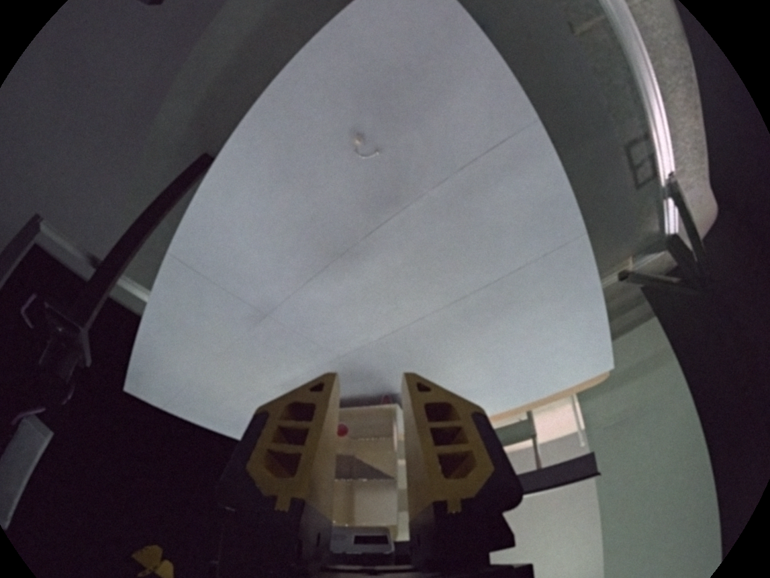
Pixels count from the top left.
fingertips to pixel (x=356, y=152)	0.112 meters.
